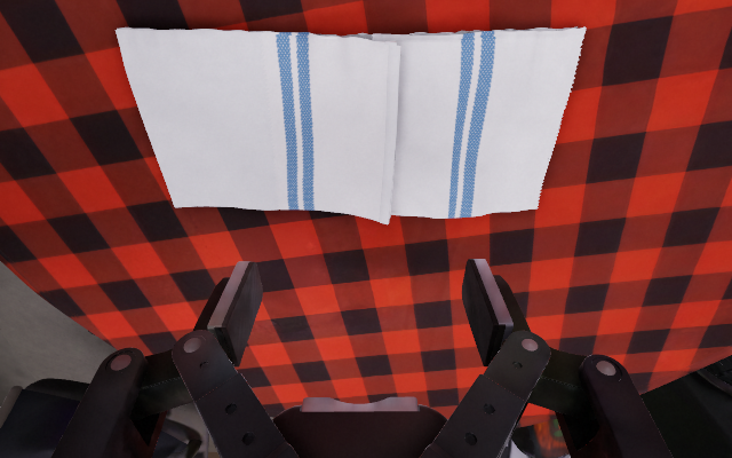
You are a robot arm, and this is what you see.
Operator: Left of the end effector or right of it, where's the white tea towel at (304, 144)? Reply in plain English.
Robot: The answer is left.
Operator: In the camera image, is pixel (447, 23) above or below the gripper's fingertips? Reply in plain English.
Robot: Pixel (447, 23) appears above the gripper's fingertips in the camera image.
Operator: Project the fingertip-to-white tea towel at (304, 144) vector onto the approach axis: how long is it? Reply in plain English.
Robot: Close to 13.5 cm.
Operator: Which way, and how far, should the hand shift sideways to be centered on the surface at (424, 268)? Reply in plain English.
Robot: 6.1 cm right, roughly.
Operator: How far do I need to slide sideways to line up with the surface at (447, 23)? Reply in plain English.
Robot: About 5.7 cm right.
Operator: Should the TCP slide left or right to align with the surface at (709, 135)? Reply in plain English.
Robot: It's right for the surface at (709, 135).
